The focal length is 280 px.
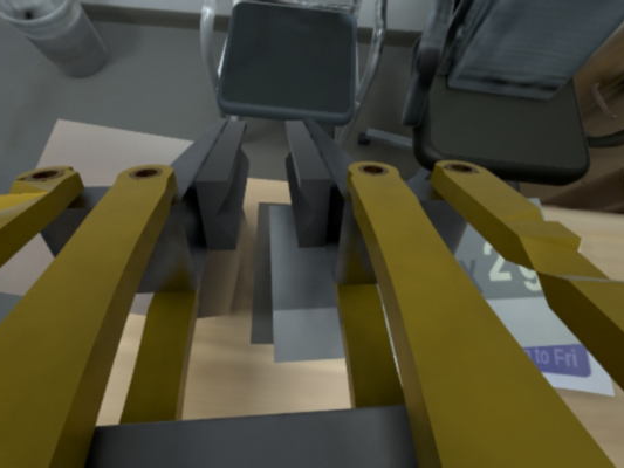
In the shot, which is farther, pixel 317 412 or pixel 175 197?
pixel 175 197

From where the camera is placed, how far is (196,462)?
0.02 meters

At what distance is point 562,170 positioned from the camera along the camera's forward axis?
2.602 feet

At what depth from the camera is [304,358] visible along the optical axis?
0.373 feet

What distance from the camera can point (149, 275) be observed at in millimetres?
58

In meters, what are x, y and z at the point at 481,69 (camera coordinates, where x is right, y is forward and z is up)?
(0.437, 0.767, 0.428)

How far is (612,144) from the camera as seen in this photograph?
81.0cm

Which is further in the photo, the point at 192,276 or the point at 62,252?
the point at 192,276

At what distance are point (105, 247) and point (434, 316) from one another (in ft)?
0.12

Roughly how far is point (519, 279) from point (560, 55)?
914 millimetres

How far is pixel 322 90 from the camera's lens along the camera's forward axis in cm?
85.5

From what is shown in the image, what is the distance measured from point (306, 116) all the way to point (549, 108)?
0.68 meters

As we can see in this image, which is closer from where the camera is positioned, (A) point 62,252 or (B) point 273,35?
(A) point 62,252

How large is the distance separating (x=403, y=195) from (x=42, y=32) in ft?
5.00

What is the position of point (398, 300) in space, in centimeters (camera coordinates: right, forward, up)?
(0.8, 2.7, -0.6)

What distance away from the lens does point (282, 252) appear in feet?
0.41

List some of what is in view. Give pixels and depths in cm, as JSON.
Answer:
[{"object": "office chair", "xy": [528, 139], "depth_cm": 80.5}, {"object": "visitor chair", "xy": [310, 53], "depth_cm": 88.7}]

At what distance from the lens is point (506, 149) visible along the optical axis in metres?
0.79
